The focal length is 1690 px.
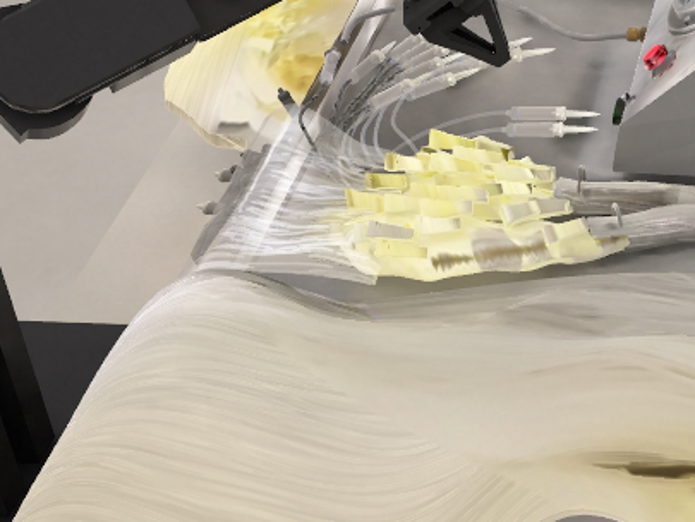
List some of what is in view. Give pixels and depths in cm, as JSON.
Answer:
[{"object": "translucent hose", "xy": [598, 38], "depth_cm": 151.5}]

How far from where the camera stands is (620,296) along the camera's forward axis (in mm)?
1253

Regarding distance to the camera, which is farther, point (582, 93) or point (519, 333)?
point (582, 93)

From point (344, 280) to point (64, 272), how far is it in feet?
5.278

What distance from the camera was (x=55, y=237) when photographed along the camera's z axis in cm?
295.4

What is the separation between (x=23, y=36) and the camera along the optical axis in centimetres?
131.6

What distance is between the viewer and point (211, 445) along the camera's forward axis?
113.3cm

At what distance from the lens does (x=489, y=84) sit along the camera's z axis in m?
1.544

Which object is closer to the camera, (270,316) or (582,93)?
(270,316)

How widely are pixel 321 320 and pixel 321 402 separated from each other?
0.113 metres

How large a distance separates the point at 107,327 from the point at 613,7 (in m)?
0.941

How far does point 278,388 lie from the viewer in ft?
3.867

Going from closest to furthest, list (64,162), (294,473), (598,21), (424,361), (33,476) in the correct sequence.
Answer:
1. (294,473)
2. (424,361)
3. (598,21)
4. (33,476)
5. (64,162)

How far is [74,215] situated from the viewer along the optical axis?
300.6 centimetres

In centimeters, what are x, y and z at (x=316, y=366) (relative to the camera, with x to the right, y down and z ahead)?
(-2.2, 7.5, 120.1)

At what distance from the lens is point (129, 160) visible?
3137 millimetres

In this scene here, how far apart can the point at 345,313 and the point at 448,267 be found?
0.085m

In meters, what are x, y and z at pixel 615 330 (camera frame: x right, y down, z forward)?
(0.194, 0.050, 1.221)
